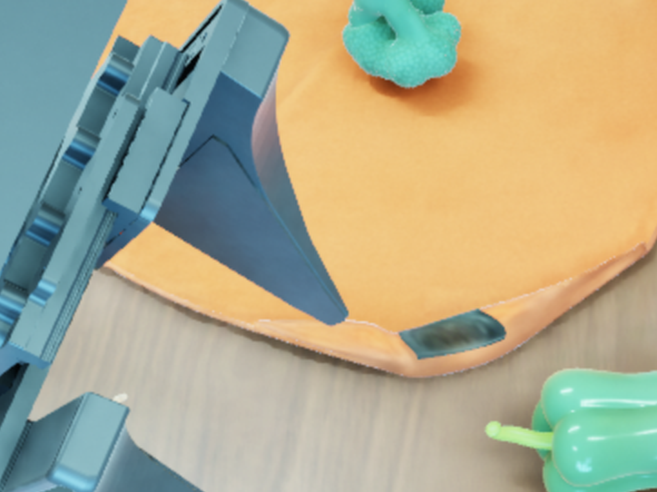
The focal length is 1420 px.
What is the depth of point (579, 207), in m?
0.585
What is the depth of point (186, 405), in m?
0.549
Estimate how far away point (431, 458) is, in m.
0.532
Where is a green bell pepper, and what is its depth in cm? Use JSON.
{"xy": [590, 422], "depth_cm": 48.6}
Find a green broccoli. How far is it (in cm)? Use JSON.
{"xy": [389, 6], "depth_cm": 59.8}
